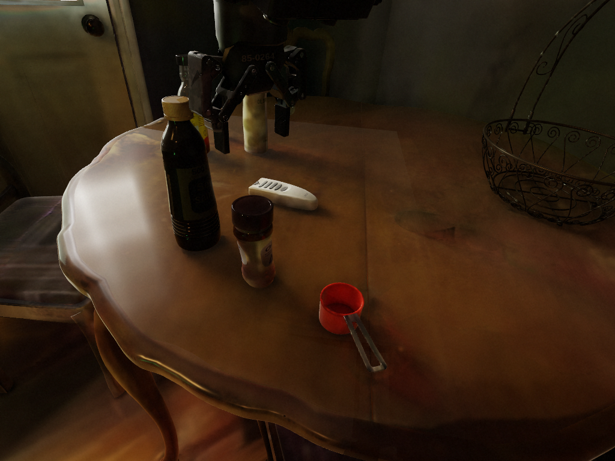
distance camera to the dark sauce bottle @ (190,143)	41.8 cm.
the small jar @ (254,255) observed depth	41.6 cm.
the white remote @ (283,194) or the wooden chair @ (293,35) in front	The white remote.
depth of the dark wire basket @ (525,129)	76.9 cm.
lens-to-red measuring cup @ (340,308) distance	42.9 cm.
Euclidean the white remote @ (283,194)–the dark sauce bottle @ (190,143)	22.1 cm.
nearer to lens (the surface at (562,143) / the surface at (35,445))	The surface at (35,445).
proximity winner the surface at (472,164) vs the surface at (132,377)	The surface at (132,377).
